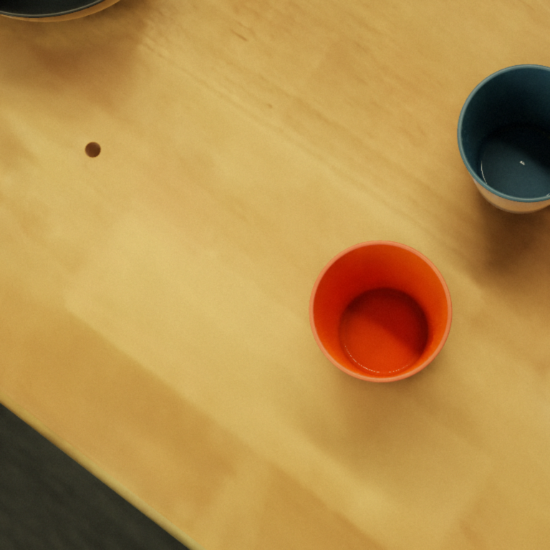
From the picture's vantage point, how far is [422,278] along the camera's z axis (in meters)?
1.069

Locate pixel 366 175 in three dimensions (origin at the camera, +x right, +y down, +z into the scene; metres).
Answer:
(0.054, -0.059, 1.135)

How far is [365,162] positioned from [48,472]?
2.701 ft

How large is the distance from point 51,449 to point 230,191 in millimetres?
788

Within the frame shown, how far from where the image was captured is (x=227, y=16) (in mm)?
1159

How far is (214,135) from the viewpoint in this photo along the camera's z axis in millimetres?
1147

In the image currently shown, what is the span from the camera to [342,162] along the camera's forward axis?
3.733ft

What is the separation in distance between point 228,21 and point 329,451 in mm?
266

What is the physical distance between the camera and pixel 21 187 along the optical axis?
1151 mm

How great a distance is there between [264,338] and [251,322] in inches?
0.48

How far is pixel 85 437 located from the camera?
3.681 feet

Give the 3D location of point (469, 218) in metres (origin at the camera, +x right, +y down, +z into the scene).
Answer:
(0.114, -0.033, 1.126)

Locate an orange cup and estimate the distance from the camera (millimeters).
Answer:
(374, 310), 1117 millimeters

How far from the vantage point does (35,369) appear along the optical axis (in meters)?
1.131

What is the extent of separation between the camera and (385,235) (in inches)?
44.42
